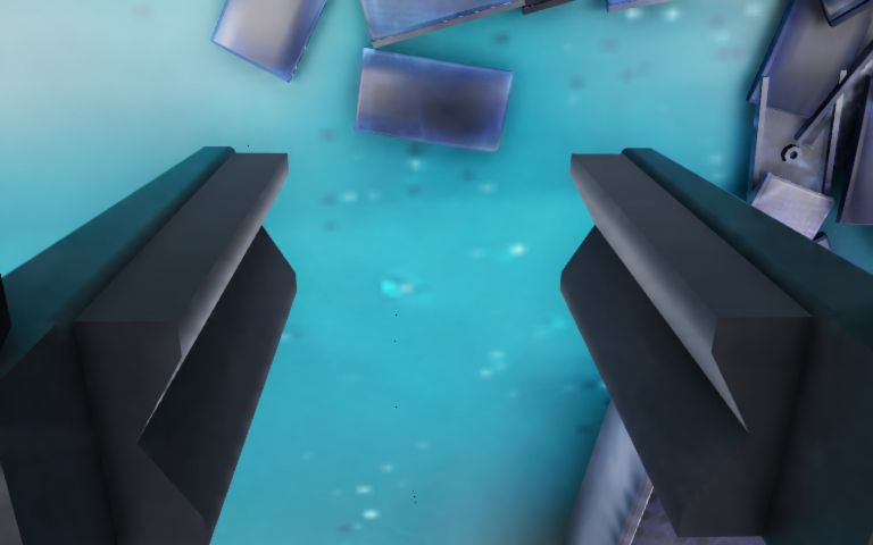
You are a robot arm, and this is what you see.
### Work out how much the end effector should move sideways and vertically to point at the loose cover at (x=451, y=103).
right 5 millimeters, then up 12 millimeters

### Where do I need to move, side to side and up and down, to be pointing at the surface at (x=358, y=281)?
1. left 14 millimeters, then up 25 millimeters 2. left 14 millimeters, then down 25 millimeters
2

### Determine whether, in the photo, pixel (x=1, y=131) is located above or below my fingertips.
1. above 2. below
1

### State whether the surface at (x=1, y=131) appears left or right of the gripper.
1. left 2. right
1

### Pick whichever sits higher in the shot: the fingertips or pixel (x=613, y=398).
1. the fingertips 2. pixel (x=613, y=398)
1

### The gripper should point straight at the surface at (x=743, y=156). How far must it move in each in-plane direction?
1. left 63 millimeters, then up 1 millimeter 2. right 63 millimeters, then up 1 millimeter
2

